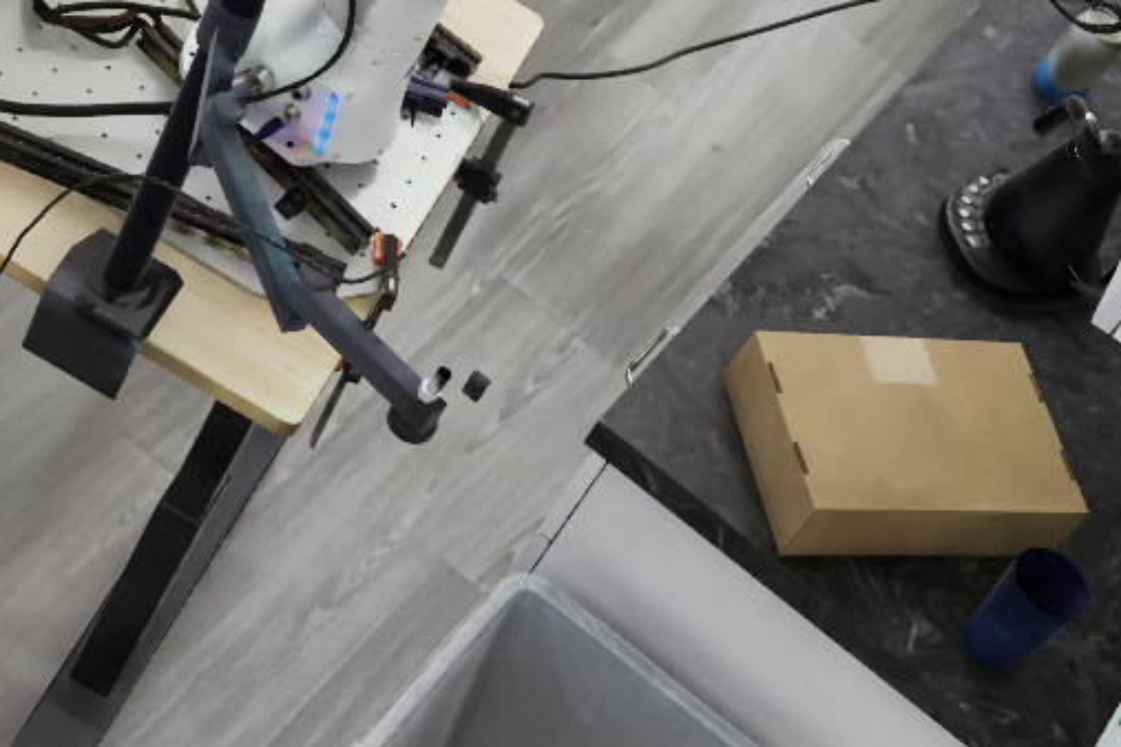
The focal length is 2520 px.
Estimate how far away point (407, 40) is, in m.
2.348
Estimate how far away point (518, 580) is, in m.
2.509
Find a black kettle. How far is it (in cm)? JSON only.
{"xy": [1075, 211], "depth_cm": 270.8}
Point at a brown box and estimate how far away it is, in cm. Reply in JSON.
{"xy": [858, 465], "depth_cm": 243.6}
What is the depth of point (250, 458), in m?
3.260
